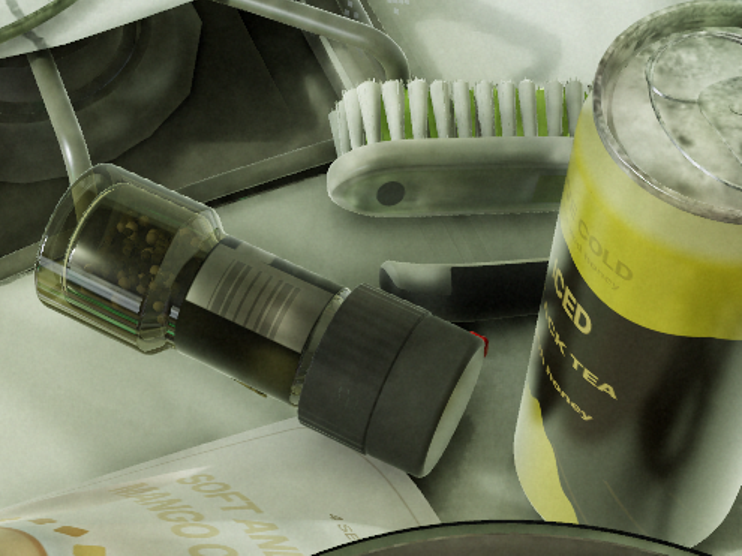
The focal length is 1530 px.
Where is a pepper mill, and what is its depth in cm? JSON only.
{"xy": [382, 358], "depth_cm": 38.0}
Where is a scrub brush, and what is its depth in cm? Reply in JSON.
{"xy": [495, 152], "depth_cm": 42.2}
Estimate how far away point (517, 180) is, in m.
0.43
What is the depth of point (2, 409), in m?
0.43
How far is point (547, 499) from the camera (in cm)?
37.6
